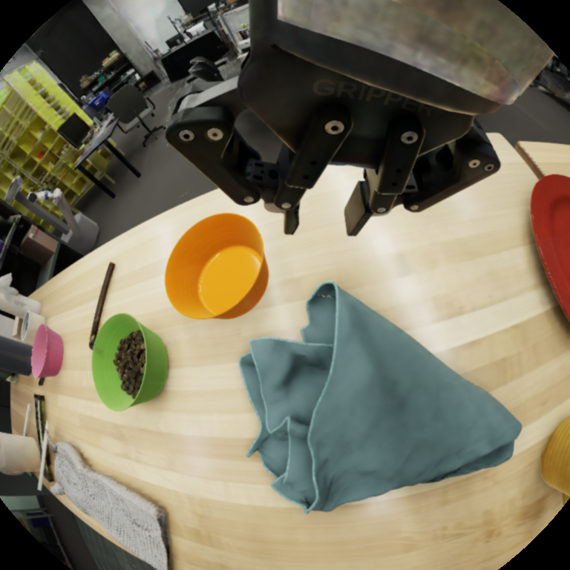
Between the orange bowl located at (231, 251) and the teal towel located at (352, 432), the one that lies farther from the camera is the orange bowl.
The green bowl located at (109, 392) sits 23.6 cm from the camera.
Looking through the camera, the spot at pixel (401, 505) is about 14.1 cm away.
Of the spot at pixel (349, 345) and the spot at pixel (159, 319), the one nearer the lens is the spot at pixel (349, 345).
